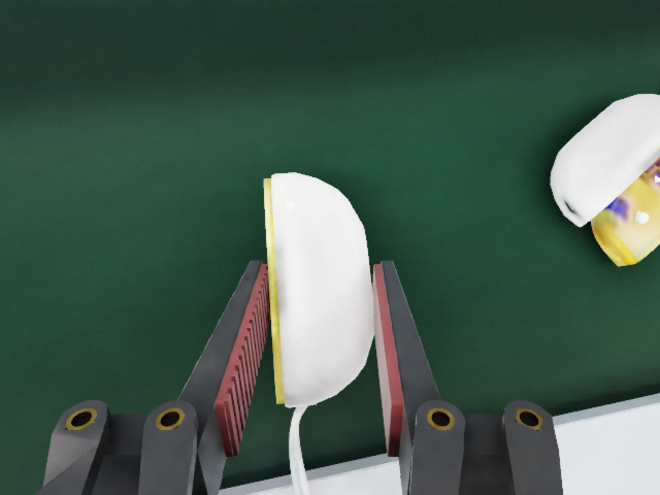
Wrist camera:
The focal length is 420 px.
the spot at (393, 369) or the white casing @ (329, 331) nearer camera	The spot at (393, 369).
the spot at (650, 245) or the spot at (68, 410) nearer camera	The spot at (68, 410).
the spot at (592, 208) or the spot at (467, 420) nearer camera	The spot at (467, 420).
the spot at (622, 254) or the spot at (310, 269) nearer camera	The spot at (310, 269).
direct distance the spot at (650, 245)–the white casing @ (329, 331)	7 in.
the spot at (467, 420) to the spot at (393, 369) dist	1 in.
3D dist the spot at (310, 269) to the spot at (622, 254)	6 in.
